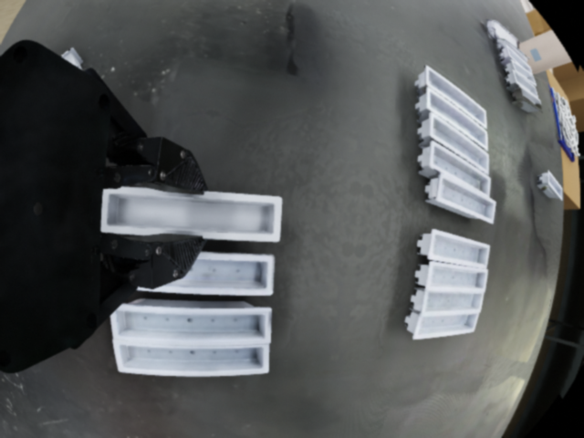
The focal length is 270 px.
In the photo, the white rectangular container at (429, 100) is found to the right of the gripper.
In camera coordinates, the white rectangular container at (429, 100) has a depth of 26.6 centimetres.
